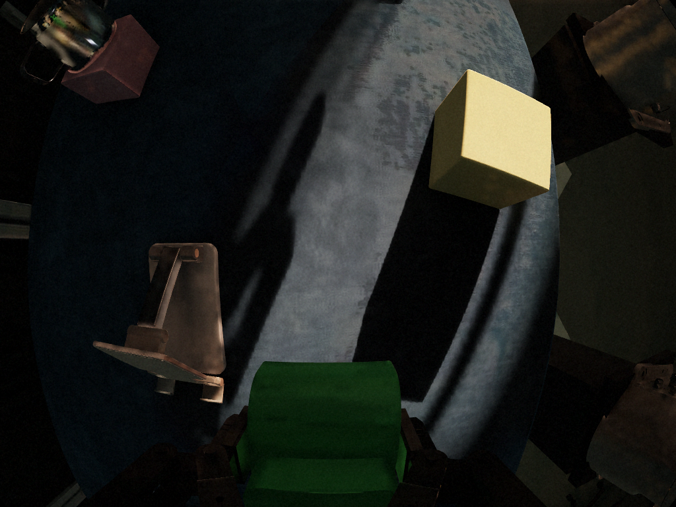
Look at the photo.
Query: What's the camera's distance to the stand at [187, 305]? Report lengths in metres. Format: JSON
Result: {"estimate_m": 0.212}
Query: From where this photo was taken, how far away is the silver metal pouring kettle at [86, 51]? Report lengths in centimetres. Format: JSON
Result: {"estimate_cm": 14.0}
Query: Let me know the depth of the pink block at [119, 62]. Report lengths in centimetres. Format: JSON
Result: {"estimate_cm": 17.3}
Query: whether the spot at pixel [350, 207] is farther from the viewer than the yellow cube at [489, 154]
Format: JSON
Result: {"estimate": true}
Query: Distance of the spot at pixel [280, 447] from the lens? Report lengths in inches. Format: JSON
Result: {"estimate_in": 3.9}
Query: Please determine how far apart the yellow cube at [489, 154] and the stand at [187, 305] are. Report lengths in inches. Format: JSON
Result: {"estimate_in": 9.8}
